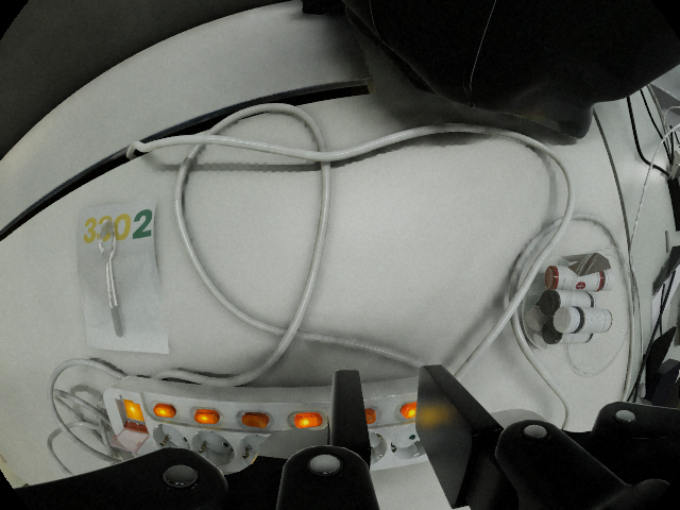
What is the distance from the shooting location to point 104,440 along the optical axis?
0.192 m

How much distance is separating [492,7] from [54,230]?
1.570 ft

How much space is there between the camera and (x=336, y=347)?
225mm

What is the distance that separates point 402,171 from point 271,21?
236 millimetres

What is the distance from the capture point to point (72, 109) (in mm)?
223

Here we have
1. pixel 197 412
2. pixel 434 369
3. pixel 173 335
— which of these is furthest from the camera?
pixel 173 335

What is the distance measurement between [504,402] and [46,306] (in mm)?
574

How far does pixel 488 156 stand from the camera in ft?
0.765

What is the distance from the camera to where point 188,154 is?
0.712 ft

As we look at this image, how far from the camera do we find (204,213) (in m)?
0.225

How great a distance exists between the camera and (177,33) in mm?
230

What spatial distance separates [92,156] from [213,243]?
0.214 meters

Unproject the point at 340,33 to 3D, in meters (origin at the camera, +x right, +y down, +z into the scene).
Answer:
(0.001, -0.240, 0.233)

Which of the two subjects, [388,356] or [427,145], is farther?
[427,145]

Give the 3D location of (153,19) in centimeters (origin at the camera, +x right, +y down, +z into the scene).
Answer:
(-22.3, -28.1, 19.0)

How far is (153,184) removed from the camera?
22.5 centimetres

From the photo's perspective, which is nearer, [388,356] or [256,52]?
[388,356]
